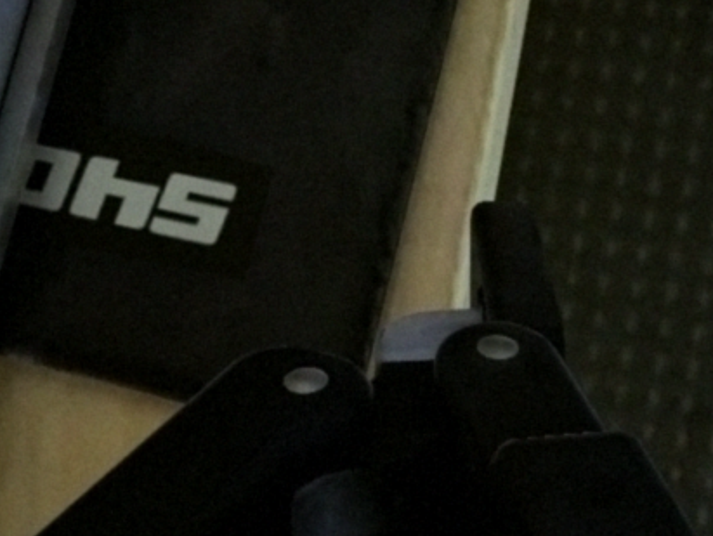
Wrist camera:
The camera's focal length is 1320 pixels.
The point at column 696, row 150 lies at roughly 1013 millimeters from the camera.
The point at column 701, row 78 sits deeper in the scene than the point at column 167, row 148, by 724 millimeters.
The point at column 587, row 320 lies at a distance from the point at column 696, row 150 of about 156 millimeters.
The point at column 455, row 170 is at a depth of 281 millimeters.
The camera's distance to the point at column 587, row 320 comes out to 1022 millimeters.
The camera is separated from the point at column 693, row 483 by 995 millimeters.
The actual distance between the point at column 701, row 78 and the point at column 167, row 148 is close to 797 millimeters.
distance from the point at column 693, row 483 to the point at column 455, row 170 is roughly 773 millimeters
